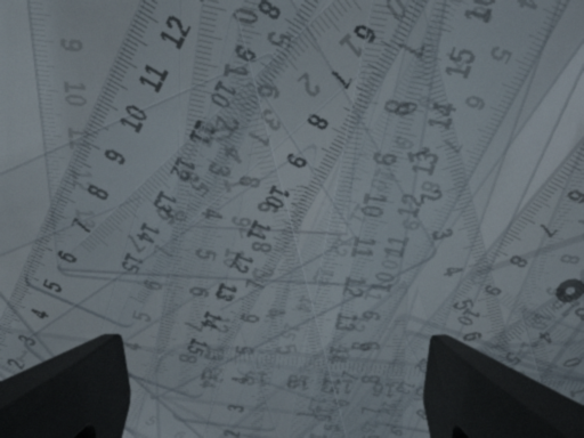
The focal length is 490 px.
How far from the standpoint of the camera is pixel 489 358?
0.221 ft

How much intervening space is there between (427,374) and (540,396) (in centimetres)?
3.1

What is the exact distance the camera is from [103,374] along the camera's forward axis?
74mm

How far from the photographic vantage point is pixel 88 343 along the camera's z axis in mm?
74

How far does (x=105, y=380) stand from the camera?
0.246ft

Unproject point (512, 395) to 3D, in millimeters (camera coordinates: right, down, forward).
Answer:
(24, 19, 54)

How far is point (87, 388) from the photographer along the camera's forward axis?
68mm

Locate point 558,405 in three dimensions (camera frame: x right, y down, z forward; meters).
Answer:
(0.028, 0.019, 0.051)

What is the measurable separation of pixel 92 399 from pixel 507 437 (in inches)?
2.15

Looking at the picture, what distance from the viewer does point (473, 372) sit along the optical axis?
0.063 metres

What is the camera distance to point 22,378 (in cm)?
5.9

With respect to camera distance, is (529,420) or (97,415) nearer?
(529,420)

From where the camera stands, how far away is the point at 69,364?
2.54 inches

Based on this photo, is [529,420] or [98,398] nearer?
[529,420]
